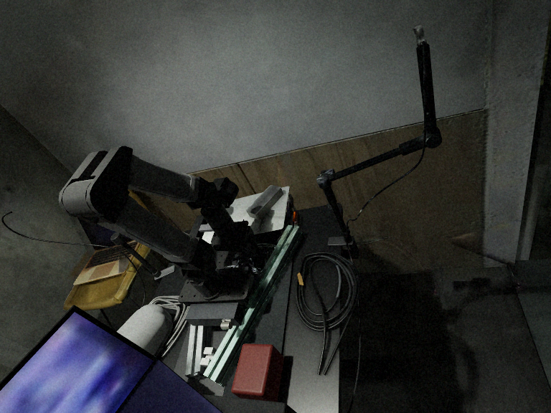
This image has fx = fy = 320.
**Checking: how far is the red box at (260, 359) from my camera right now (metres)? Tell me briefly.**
Close to 0.63 m.

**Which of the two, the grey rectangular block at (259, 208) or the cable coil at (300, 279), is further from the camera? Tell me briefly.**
The grey rectangular block is deeper.

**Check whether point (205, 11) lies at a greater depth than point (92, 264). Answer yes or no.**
No

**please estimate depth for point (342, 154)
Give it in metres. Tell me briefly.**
About 1.25 m from the camera.

